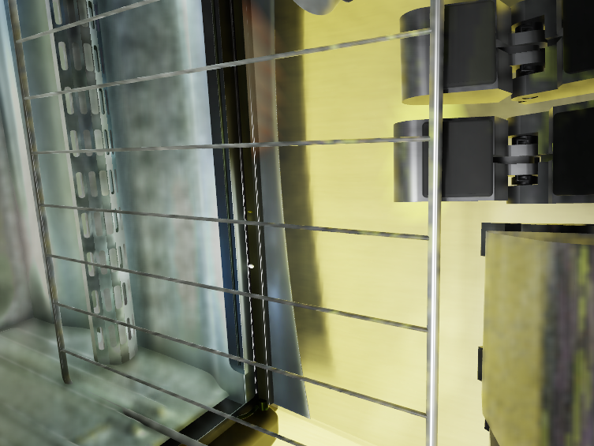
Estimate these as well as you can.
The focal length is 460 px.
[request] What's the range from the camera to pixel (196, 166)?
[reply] Close to 229 mm.
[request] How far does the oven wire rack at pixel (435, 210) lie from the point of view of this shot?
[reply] I'd say 118 mm.
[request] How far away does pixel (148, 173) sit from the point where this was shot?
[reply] It's 258 mm away.
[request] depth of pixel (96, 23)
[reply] The depth is 248 mm.
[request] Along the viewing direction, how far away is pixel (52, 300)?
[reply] Approximately 240 mm.
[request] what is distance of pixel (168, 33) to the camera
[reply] 228 mm, roughly.
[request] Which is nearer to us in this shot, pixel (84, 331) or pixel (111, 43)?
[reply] pixel (111, 43)
